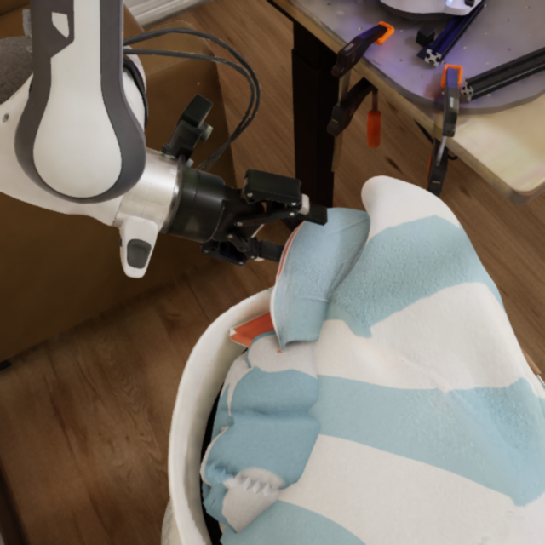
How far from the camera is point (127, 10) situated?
1.483 metres

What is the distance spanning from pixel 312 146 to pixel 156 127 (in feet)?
1.067

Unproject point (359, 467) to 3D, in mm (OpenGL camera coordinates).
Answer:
(83, -185, -588)

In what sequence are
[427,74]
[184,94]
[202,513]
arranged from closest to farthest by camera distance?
[202,513]
[427,74]
[184,94]

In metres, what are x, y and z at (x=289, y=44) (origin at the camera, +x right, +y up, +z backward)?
(0.054, 0.745, -2.026)

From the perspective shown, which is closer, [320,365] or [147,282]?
[320,365]

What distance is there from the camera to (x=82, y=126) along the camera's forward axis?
1.498 ft

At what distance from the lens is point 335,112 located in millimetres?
899

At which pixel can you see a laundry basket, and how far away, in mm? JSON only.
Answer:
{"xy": [206, 356], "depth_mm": 698}

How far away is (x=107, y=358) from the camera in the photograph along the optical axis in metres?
1.515

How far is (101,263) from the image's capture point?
1332 millimetres

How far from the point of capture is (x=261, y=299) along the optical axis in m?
0.719

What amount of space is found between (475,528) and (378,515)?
8.4cm

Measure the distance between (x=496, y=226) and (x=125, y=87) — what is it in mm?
1349

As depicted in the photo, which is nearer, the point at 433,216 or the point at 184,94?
the point at 433,216

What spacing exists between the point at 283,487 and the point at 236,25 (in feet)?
5.936

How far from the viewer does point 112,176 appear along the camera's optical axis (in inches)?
19.07

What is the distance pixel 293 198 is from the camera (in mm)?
631
